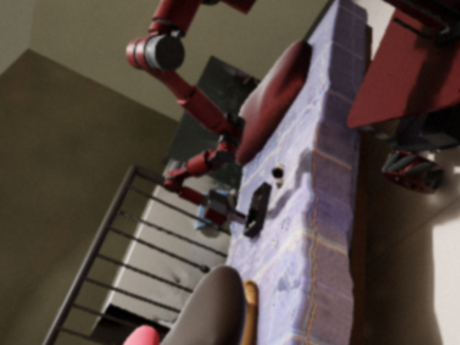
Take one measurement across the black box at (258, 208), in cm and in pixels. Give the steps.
Physical span ≈ 22.2 cm
Endpoints: (251, 238), (265, 181)
Span in pixels = √((265 - 251)² + (238 - 181)²) = 59 px
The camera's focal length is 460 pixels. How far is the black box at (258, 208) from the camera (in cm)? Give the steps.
Depth = focal length × physical span / span in pixels = 460 × 22.2 / 59 = 173.1 cm
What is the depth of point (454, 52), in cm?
107.8
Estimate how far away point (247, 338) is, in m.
1.20
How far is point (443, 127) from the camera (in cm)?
119.9
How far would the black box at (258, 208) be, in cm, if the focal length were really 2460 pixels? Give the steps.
Depth = focal length × physical span / span in pixels = 2460 × 22.2 / 59 = 925.6 cm
